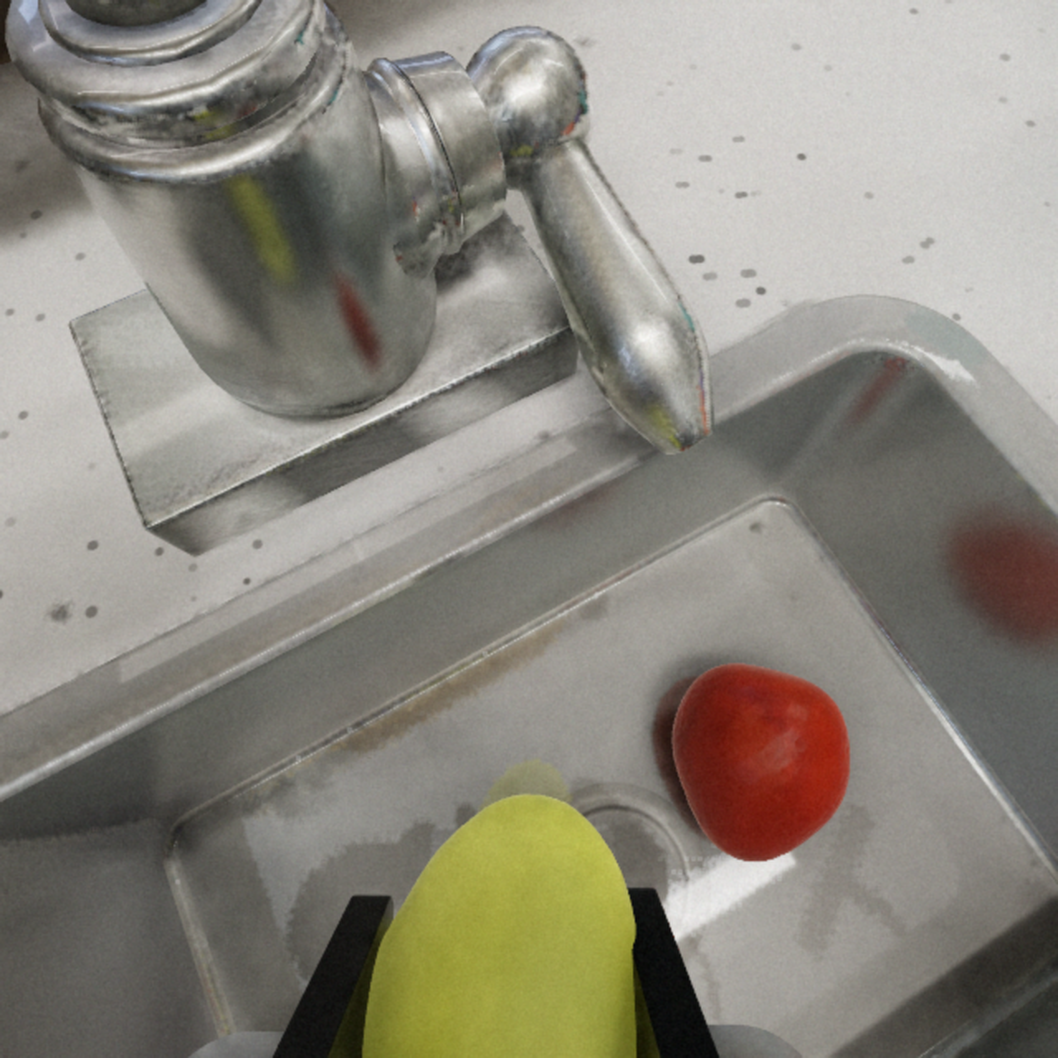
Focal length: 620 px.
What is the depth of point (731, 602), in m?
0.189
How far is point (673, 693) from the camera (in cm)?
18.1
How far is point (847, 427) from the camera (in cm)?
16.3
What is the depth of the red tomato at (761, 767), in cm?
14.6
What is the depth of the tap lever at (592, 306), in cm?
9.8
